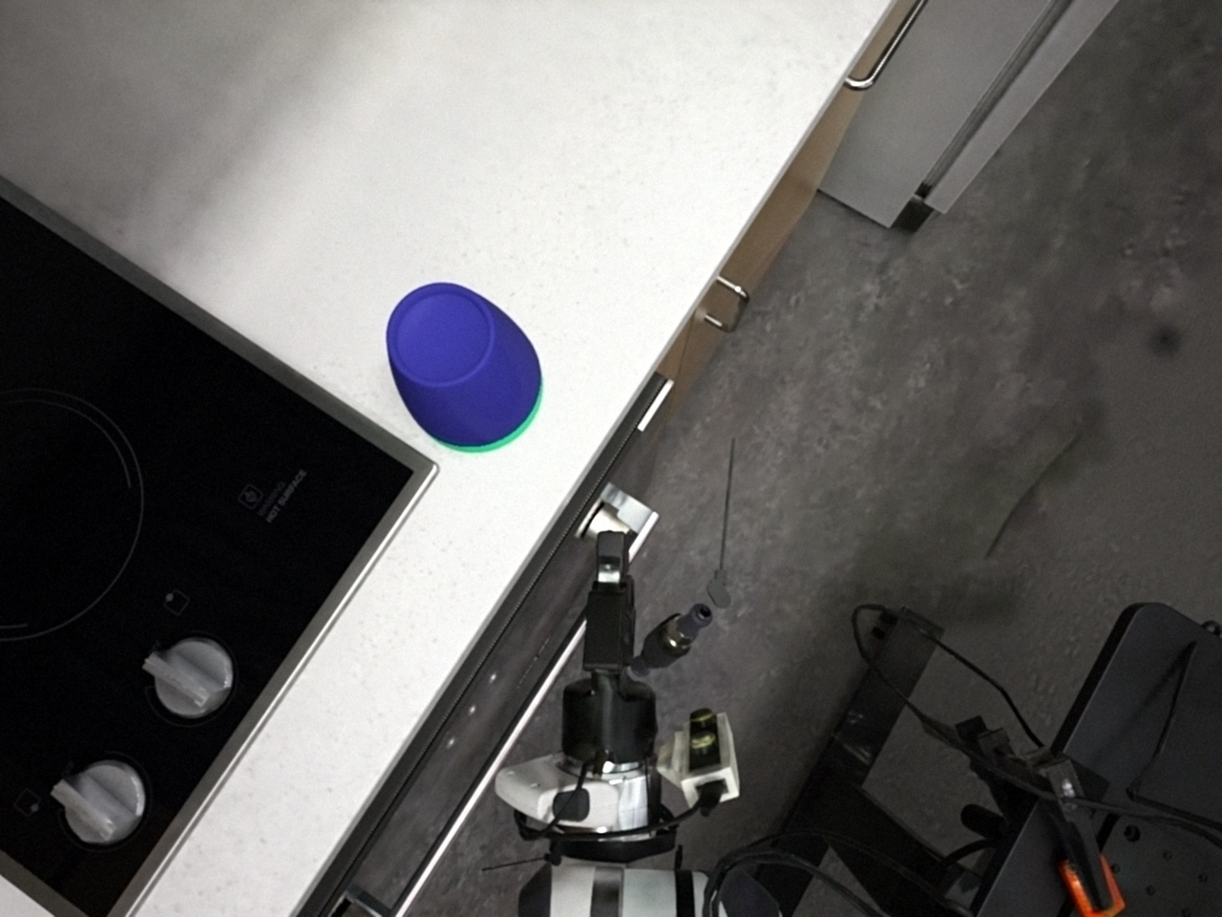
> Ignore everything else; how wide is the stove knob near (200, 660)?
About 41 mm, judging by the image.
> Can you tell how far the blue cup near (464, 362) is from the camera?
That's 371 mm.
